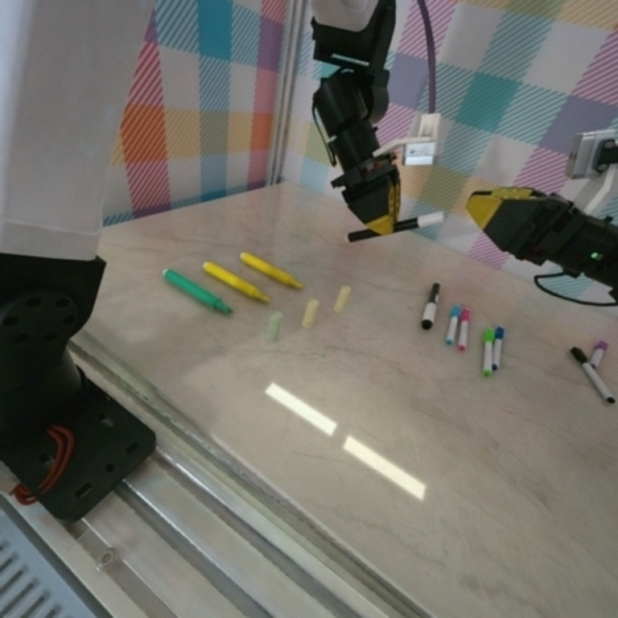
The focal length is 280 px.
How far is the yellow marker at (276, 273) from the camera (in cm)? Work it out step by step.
Actual span ≈ 12.3 cm
Endpoints: (240, 254), (303, 287)
Span in pixels = √((303 − 240)² + (287 − 254)²) = 71 px
Depth = focal length × actual span / span in pixels = 280 × 12.3 / 71 = 48.5 cm
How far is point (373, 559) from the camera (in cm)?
21.7
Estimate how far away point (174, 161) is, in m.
0.588
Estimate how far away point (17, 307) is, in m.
0.151
